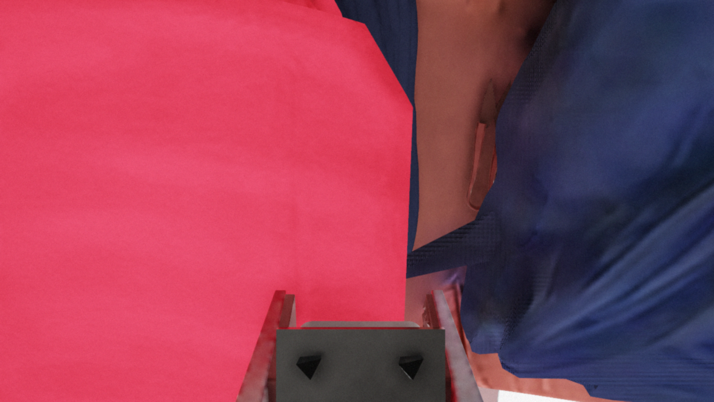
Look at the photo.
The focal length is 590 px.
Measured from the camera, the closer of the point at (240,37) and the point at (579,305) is the point at (240,37).
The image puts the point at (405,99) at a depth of 19.2 cm.
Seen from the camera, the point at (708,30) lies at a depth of 36.3 cm.
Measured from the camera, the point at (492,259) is 43.9 cm away.
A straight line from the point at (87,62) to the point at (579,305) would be 32.0 cm long.
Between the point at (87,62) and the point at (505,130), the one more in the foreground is the point at (87,62).
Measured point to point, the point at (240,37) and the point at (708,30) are 31.2 cm apart.
